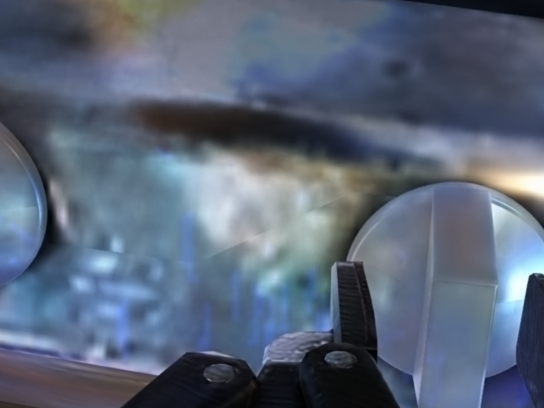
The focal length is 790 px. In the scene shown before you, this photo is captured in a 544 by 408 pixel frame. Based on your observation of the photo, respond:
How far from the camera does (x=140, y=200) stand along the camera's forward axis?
0.628 feet

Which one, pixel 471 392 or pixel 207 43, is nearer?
pixel 471 392

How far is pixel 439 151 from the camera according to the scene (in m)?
0.181

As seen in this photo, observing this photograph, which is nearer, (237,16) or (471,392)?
(471,392)

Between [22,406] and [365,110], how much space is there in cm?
20.4

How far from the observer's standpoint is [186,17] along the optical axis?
20.1 centimetres

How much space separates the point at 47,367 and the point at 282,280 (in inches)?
4.07

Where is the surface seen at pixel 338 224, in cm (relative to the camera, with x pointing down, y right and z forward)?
(0.5, 1.6, 18.7)

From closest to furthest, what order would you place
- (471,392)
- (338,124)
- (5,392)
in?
(471,392) < (338,124) < (5,392)

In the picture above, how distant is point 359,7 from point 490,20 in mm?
33

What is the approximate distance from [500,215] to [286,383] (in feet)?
0.243

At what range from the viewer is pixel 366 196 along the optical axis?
184 mm

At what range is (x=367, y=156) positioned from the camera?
0.599ft

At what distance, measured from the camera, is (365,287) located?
0.494ft

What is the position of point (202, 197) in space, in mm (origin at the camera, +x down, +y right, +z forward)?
(-2, -17, 189)

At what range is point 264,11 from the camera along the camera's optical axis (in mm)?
202

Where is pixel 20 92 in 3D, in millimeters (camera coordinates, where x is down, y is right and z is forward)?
(-27, -61, 191)

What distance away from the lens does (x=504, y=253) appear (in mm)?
176

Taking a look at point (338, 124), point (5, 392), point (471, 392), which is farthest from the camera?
point (5, 392)

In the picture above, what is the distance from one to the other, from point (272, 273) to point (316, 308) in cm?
1.4

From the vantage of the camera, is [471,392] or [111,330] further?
[111,330]

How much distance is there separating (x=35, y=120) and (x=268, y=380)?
98mm

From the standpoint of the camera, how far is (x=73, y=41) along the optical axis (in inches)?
7.80
